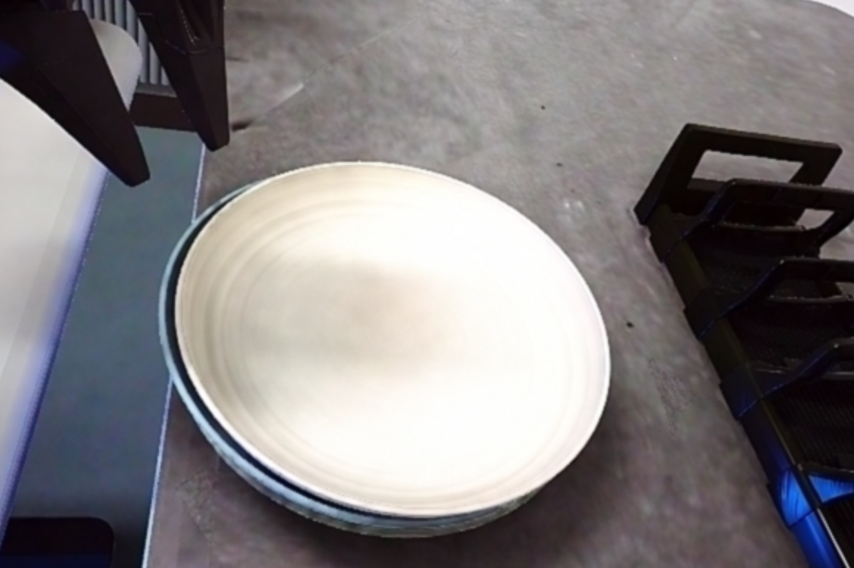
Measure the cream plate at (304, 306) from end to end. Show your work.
Real size ≈ 19.7 cm
Opposite edges: (181, 269), (603, 410)
Size in pixels = √((603 − 181)² + (410 − 269)²) = 445 px
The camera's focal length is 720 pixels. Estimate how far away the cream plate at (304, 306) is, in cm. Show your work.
Distance from the camera = focal length × real size / size in pixels = 720 × 19.7 / 445 = 31.9 cm
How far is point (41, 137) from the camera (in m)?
0.416
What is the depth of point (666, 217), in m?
0.474
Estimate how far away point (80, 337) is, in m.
1.172
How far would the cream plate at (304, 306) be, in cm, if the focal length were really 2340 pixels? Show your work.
Distance from the camera = focal length × real size / size in pixels = 2340 × 19.7 / 445 = 103.6 cm
